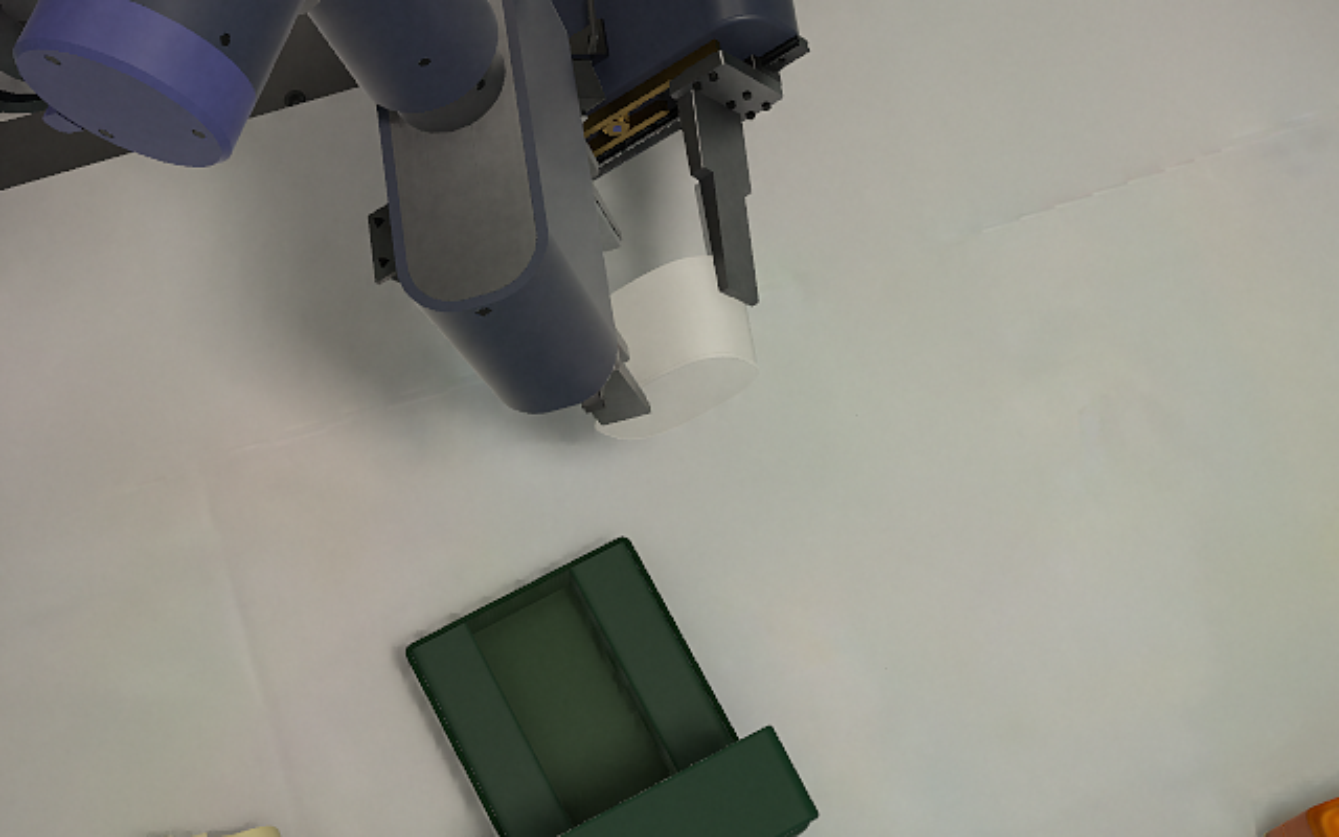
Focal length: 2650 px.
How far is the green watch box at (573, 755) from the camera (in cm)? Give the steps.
Actual size ≈ 10.3 cm
Edge pixels: (479, 804), (708, 686)
Size in pixels = √((708 - 479)² + (804 - 686)²) = 258 px
Depth = focal length × actual size / size in pixels = 2650 × 10.3 / 258 = 105.8 cm
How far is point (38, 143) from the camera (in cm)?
153.5
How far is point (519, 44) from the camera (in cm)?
82.0
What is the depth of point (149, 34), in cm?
64.5
